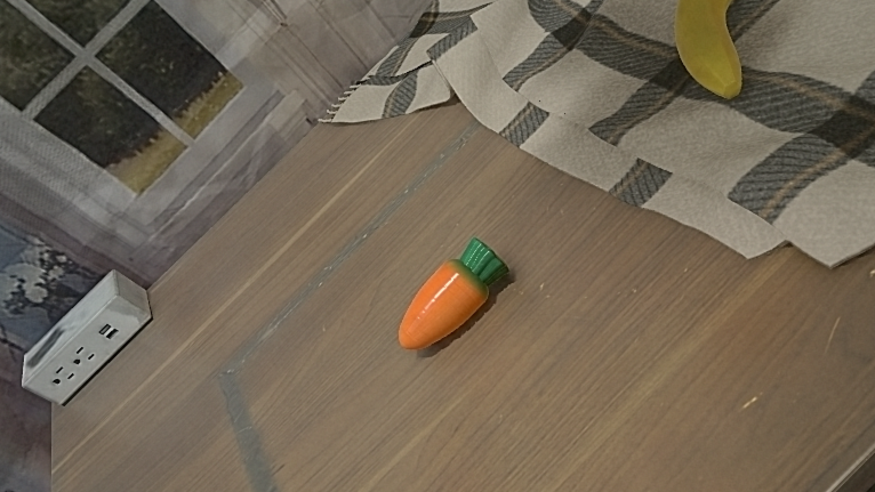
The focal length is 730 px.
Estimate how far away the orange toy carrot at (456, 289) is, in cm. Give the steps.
True size ≈ 9.1 cm
Edge pixels: (401, 345), (494, 252)
Size in the image = √((494 - 401)² + (345 - 252)²) = 132 px
Depth = focal length × true size / size in the image = 730 × 9.1 / 132 = 50.3 cm
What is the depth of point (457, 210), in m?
0.606
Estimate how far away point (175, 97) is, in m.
0.778
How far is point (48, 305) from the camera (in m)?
0.828
